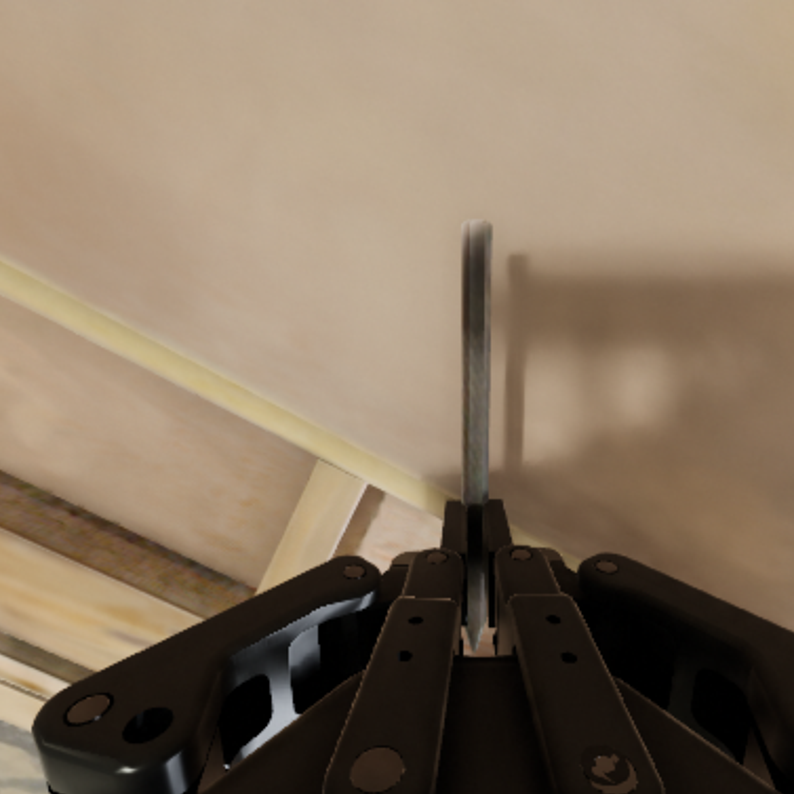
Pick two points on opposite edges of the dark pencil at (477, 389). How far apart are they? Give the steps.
Physical size: about 13.2 cm
Endpoints: (477, 219), (477, 648)
Size in pixels = 648 - 219 = 429 px
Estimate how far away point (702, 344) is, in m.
0.18
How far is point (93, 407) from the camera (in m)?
0.23
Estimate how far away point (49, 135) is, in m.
0.17
